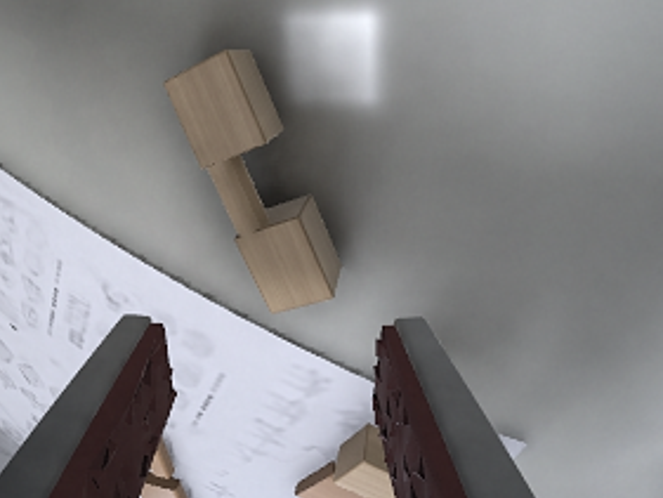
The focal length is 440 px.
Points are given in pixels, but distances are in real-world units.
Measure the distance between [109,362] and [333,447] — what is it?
0.448 ft

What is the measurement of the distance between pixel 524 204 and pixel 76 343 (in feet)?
0.60

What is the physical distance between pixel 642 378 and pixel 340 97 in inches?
6.26

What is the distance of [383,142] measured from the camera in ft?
0.39

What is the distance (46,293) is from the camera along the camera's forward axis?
159 millimetres

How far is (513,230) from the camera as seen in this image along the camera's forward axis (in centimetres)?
12.4

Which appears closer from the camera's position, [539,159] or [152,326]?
[152,326]

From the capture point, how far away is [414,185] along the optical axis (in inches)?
4.80

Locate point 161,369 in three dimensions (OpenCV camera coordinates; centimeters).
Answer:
(-2.7, 2.0, 6.5)

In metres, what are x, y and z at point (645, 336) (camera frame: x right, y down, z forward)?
(0.117, 0.036, 0.134)

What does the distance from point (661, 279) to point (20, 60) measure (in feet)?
0.79

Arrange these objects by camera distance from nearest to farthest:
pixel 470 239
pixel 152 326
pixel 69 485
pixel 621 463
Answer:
1. pixel 69 485
2. pixel 152 326
3. pixel 470 239
4. pixel 621 463

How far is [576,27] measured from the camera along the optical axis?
0.10 meters

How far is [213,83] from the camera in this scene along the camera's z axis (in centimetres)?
9.7

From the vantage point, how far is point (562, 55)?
0.330 feet

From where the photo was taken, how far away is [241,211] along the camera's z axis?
11.0 centimetres

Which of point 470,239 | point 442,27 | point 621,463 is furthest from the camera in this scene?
point 621,463

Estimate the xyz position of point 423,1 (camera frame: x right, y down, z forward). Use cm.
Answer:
(2.5, -6.4, 10.0)

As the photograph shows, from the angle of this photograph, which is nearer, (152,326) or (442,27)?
(152,326)

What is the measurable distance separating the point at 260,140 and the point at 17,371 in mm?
199

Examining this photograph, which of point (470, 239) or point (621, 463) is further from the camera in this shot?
point (621, 463)

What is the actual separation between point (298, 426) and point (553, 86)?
0.15 m

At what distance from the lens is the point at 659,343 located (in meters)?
0.14
